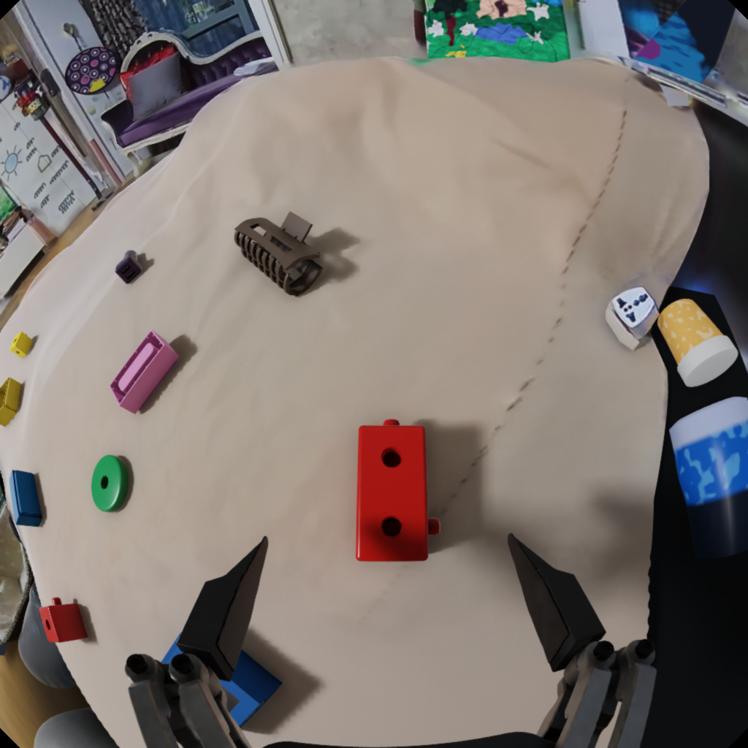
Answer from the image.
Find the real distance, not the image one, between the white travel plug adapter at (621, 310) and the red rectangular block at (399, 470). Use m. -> 0.226 m
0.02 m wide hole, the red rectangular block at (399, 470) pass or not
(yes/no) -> no
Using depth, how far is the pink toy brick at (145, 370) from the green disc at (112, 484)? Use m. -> 0.098 m
